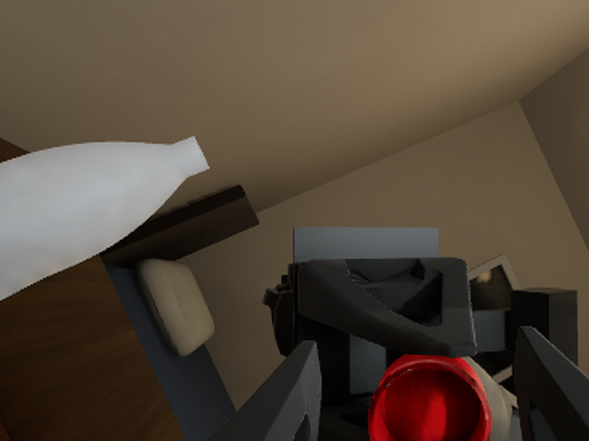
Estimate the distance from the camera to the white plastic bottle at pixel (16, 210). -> 34.6 centimeters.
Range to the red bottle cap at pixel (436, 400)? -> 13.7 centimeters.
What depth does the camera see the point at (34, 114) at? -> 84.2 centimeters.
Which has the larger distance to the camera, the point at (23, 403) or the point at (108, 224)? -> The point at (23, 403).
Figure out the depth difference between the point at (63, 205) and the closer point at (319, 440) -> 17.4 centimeters.
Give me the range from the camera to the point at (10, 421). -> 51.5 centimeters.
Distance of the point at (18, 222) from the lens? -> 34.6 centimeters.
